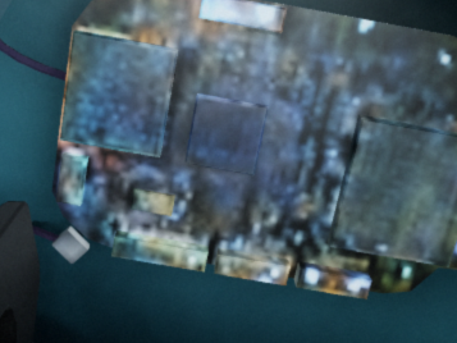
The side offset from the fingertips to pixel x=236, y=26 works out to 0.9 centimeters to the left.
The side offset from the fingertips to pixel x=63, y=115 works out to 3.3 centimeters to the left.
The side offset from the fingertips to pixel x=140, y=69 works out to 2.2 centimeters to the left.
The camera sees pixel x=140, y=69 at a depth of 9.7 centimeters.
